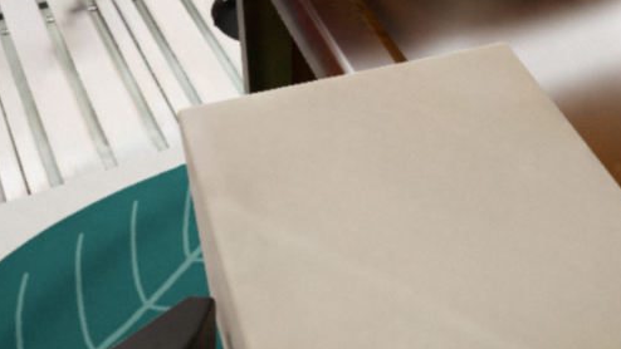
- viewer distance to the surface at (500,318) (mm): 75
- camera range to the surface at (562,288) (mm): 78
- distance camera to the surface at (412,324) (mm): 75
